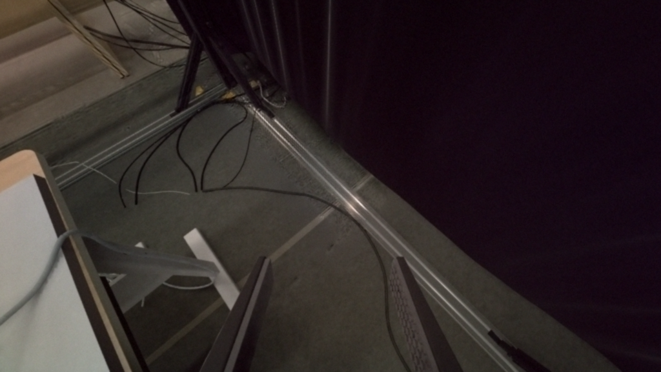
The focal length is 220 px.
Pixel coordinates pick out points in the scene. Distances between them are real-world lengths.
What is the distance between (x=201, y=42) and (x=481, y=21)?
116.3cm

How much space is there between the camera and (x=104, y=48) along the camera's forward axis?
48.17 inches

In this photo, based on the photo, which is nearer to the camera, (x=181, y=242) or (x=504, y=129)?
(x=504, y=129)

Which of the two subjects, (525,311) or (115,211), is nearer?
(525,311)

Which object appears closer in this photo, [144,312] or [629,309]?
[629,309]

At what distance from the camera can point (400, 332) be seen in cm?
82.9

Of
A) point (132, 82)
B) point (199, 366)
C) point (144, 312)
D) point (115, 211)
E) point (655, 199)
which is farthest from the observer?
point (132, 82)

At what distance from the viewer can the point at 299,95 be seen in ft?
3.91

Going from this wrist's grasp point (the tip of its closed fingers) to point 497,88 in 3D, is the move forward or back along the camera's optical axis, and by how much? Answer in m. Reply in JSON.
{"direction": "forward", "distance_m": 0.302}

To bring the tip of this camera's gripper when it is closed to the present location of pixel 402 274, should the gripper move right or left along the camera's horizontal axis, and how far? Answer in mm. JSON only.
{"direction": "right", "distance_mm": 39}

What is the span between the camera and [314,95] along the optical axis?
1.07 meters

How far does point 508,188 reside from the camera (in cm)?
57.5

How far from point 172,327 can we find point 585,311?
4.567 ft

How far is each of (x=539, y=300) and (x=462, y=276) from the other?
0.24m

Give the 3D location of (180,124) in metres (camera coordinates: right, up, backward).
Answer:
(-0.806, 0.328, -1.197)

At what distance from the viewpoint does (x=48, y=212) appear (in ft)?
1.15

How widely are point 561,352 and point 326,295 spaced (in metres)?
0.87

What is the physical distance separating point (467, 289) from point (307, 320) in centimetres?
64.1

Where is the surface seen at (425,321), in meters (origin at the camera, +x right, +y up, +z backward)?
(0.041, -0.059, -0.097)

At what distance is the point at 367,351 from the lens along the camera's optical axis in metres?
0.81

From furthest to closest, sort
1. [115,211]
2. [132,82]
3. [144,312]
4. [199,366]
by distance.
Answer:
[132,82], [115,211], [144,312], [199,366]

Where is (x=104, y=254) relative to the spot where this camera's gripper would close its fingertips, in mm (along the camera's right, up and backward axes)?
(-445, -87, -291)

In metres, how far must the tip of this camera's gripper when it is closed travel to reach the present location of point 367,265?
0.84

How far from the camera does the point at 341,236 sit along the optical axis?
971 mm

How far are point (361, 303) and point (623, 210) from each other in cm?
74.7

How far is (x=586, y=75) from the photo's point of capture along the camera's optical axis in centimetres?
34.0

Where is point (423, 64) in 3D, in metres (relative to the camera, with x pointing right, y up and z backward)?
(0.227, 0.298, -0.546)
